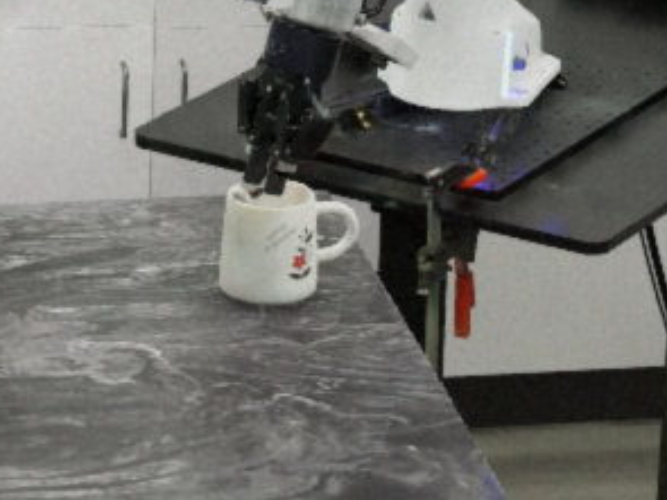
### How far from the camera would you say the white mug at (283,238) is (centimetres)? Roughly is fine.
About 447 centimeters.

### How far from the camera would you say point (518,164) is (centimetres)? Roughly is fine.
About 488 centimeters.

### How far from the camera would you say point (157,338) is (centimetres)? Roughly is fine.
About 440 centimeters.

